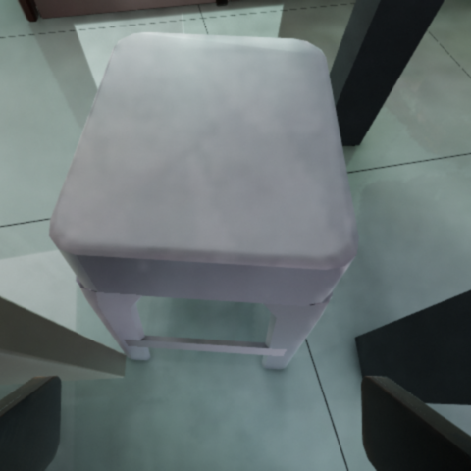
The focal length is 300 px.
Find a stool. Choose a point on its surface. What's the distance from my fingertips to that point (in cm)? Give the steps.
Where the fingertips would meet: at (211, 390), depth ≈ 9.8 cm
Stool: at (206, 156), depth ≈ 27.5 cm
Forward = object depth - fingertip depth = 27.5 - 9.8 = 17.7 cm
Right of the fingertips ≈ -0.7 cm
Down from the fingertips ≈ -12.2 cm
Distance = sqrt(forward^2 + right^2 + down^2) = sqrt(17.7^2 + (-0.7)^2 + (-12.2)^2) = 21.5 cm
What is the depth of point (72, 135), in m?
0.852
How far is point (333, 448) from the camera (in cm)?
51.6
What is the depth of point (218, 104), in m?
0.308
